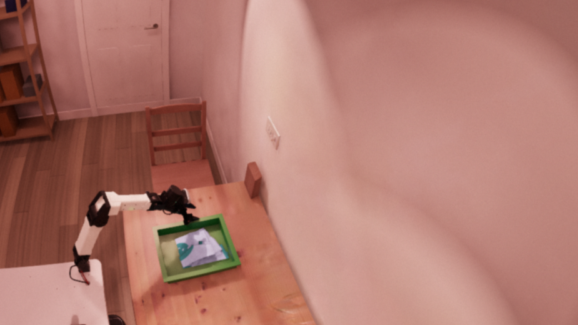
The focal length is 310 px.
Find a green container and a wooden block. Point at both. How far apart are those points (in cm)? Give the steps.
Green container: pixel (217, 227), depth ≈ 149.8 cm
Wooden block: pixel (253, 174), depth ≈ 160.8 cm
Gap across the image ≈ 31.0 cm
Depth gap = 160.8 - 149.8 = 11.0 cm
Straight-line distance = √(gap across the image² + depth gap²) = √(31.0² + 11.0²) = 32.9 cm
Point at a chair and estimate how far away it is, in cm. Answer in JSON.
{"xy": [189, 175], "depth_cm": 209.9}
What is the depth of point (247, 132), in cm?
184.5
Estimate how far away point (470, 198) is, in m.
0.53
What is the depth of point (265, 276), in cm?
134.8
